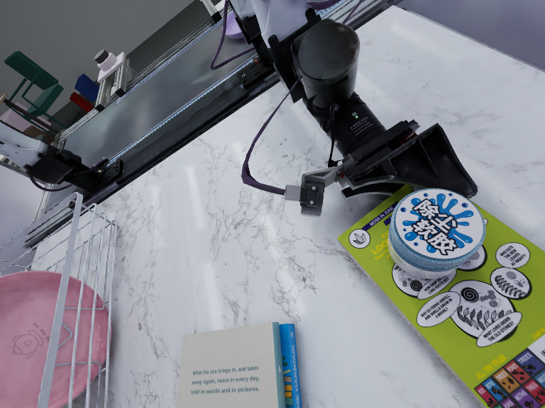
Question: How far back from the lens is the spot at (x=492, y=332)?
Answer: It's about 208 mm away.

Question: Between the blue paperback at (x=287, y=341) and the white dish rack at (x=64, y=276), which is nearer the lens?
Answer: Going with the blue paperback.

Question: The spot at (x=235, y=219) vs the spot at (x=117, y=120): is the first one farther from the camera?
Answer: Nope

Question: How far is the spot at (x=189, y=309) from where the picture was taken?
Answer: The camera is 391 mm from the spot at (x=189, y=309).

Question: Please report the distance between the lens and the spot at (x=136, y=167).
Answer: The depth is 677 mm.

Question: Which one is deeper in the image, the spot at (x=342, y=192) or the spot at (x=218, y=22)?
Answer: The spot at (x=218, y=22), by depth.

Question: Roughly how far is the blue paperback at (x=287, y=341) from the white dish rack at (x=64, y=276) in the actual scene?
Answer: Straight line: 353 mm.

